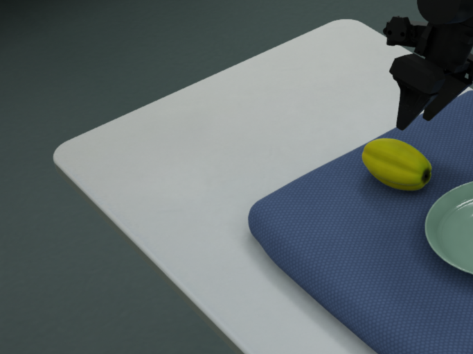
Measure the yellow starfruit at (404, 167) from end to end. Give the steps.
Real span ≈ 9.9 cm
Opposite edges: (364, 148), (429, 180)
Apparent span = sqrt((429 - 364)^2 + (180 - 148)^2) = 72 px
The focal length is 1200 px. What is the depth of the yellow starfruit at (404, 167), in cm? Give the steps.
Depth = focal length * real span / apparent span = 1200 * 9.9 / 72 = 165.0 cm
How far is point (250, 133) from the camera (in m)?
1.855
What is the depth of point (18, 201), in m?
2.989
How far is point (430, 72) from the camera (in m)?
1.487
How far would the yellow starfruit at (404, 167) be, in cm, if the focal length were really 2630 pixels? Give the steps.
Depth = focal length * real span / apparent span = 2630 * 9.9 / 72 = 361.6 cm
